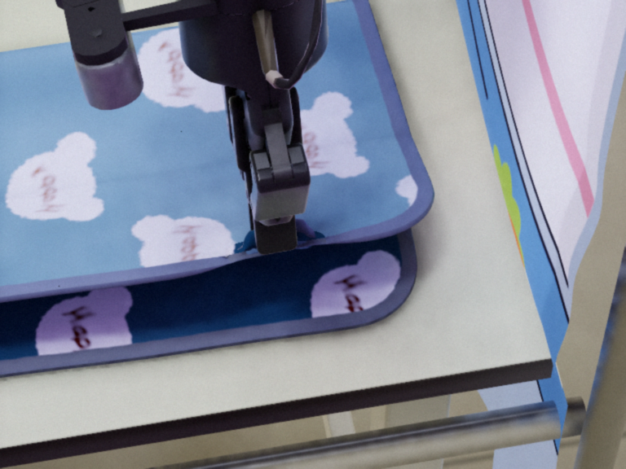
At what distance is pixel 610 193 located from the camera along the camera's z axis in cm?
224.6

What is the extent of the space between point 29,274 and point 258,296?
0.428ft

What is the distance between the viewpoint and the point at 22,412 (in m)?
1.296

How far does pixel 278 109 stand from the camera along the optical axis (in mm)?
1191

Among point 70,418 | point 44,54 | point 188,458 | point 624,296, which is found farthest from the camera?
point 188,458

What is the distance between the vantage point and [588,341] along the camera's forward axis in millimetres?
2165

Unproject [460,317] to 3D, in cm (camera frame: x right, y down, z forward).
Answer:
(8.2, 4.7, 132.7)

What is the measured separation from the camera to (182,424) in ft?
4.267

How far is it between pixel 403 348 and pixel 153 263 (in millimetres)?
148

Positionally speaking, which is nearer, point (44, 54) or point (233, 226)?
point (233, 226)

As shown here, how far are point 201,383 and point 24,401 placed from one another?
97 millimetres

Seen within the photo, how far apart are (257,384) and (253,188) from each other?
0.148m

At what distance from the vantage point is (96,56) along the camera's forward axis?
3.686 ft

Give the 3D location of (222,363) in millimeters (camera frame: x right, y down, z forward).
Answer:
(-50, 71, 1312)

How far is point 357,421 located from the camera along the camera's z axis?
2122mm

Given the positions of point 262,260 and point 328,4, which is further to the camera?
point 328,4

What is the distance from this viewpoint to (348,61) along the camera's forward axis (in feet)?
4.602

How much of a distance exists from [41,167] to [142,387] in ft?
0.489

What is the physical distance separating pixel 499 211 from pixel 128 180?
21.2 centimetres

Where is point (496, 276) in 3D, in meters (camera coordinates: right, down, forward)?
(0.103, 0.024, 1.341)

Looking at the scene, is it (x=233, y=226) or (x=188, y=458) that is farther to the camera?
(x=188, y=458)

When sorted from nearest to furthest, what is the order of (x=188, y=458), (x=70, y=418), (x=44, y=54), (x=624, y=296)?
1. (x=624, y=296)
2. (x=70, y=418)
3. (x=44, y=54)
4. (x=188, y=458)

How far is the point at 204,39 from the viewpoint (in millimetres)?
1169
